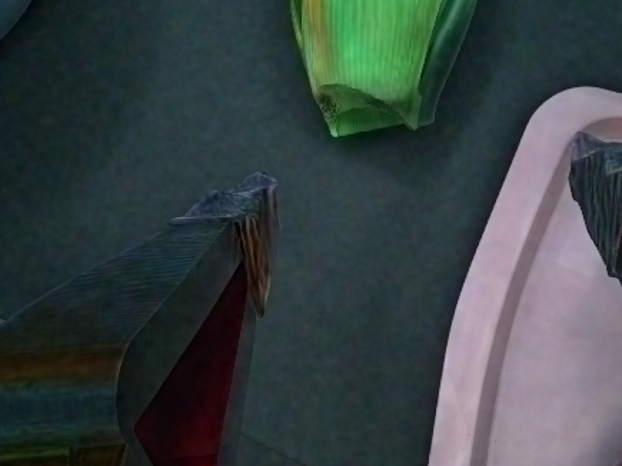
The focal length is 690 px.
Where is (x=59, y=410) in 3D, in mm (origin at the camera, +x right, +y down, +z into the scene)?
(-27, 19, 77)

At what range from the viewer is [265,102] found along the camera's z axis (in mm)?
210

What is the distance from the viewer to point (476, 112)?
20.4 cm

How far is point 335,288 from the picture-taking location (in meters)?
0.213

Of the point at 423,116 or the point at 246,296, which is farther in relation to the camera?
the point at 423,116

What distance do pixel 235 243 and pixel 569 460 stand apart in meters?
0.144

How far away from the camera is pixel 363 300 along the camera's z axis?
0.696 feet

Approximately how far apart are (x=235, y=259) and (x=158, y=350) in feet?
0.121

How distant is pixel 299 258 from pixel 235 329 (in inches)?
3.52

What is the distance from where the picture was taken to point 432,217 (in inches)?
8.19

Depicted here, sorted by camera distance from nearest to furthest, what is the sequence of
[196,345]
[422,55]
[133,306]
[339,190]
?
[133,306], [196,345], [422,55], [339,190]

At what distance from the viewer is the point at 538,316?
8.06 inches

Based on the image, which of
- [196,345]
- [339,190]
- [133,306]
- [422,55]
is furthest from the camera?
[339,190]

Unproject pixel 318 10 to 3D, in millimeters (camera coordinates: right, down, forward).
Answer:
(2, -55, 170)

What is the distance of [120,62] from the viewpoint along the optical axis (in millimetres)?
213

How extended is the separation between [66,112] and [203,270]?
0.131 metres

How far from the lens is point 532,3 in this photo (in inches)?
7.86

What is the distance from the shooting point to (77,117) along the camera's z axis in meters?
0.215

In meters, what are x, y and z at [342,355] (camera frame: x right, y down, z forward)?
(0.010, 0.038, 0.214)

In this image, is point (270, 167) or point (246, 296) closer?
point (246, 296)

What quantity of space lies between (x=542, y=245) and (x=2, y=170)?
0.165 meters

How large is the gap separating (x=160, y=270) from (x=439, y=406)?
0.409 feet

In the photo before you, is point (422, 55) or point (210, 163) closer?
point (422, 55)
